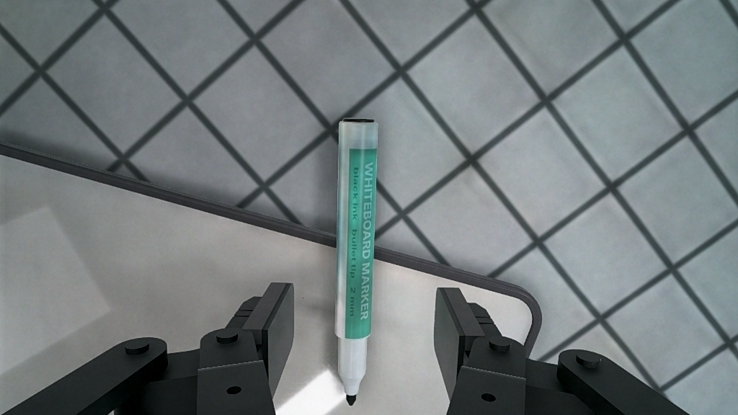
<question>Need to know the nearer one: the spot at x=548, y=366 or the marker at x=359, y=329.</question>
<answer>The spot at x=548, y=366</answer>
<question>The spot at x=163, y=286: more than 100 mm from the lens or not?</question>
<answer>Yes</answer>
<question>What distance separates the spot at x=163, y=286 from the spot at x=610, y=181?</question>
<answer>Roughly 197 mm</answer>
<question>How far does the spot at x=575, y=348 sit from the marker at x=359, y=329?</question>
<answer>Roughly 102 mm</answer>
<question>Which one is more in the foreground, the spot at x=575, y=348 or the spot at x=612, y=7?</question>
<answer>The spot at x=612, y=7</answer>
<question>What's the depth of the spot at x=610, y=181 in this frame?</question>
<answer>Roughly 201 mm</answer>
